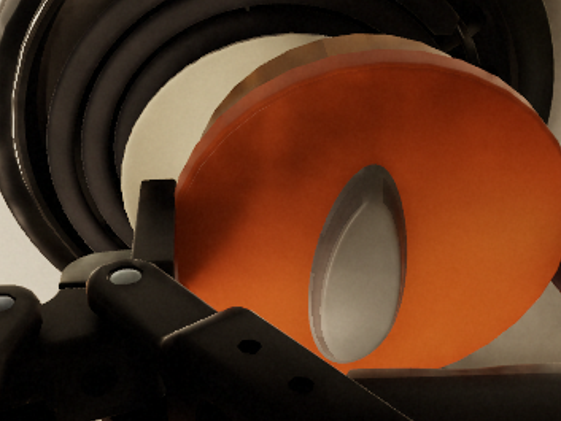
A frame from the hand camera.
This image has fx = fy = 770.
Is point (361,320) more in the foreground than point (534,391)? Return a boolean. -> false
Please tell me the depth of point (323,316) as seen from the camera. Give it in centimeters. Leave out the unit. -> 15.6
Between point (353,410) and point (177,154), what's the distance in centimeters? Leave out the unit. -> 17.4
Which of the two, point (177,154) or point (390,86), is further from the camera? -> point (177,154)
